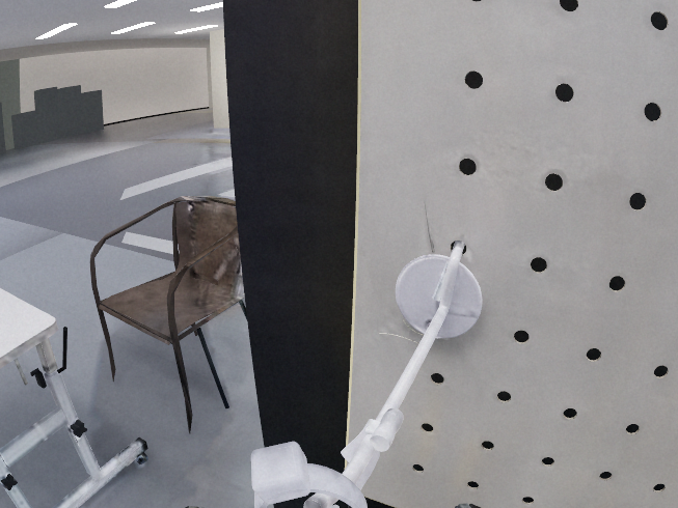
Pixel (102, 243) is how far from the camera?
A) 45.4 centimetres
B) 160.9 centimetres
C) 85.5 centimetres
B)

distance from camera to pixel (387, 269)?
A) 16.8 centimetres
B) 37.0 centimetres
C) 24.9 centimetres
A)

Which is further off, pixel (234, 138) or pixel (495, 265)?
A) pixel (495, 265)
B) pixel (234, 138)
B)

Estimate, in the real 3D scene, the distance from pixel (620, 390) to pixel (102, 243).
A) 90.1 centimetres
B) 181.1 centimetres
C) 44.8 centimetres
B)

What is the direct line distance between pixel (387, 269) and pixel (517, 251)?
A) 0.6 centimetres
B) 2.5 centimetres
C) 5.0 centimetres
D) 1.3 centimetres
C)

depth from camera for pixel (401, 244)
A) 5.9 centimetres
B) 16.2 centimetres
C) 26.9 centimetres
D) 9.8 centimetres
B)

From the camera, how far is pixel (517, 251)?
A) 22.6 centimetres
B) 14.4 centimetres
C) 9.1 centimetres
B)

